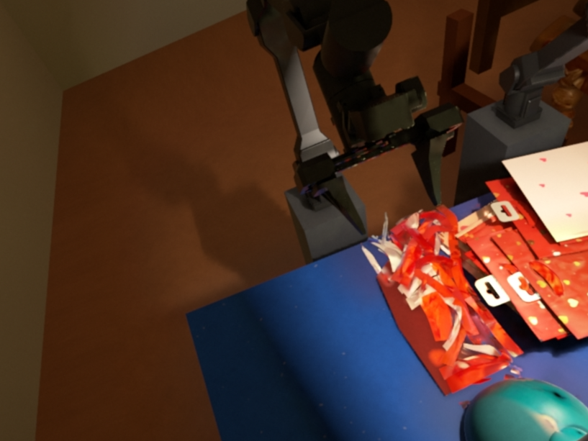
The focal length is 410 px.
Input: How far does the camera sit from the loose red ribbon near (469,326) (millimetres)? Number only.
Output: 636
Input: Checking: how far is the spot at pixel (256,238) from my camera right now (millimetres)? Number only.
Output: 1531
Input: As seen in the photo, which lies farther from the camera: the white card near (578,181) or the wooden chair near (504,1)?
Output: wooden chair
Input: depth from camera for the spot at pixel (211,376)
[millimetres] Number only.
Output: 692
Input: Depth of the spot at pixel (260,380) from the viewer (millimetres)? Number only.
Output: 671
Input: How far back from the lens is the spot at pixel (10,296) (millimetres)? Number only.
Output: 1336
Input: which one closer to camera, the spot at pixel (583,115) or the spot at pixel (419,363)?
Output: spot at pixel (419,363)
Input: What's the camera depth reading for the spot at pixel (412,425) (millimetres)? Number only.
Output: 586
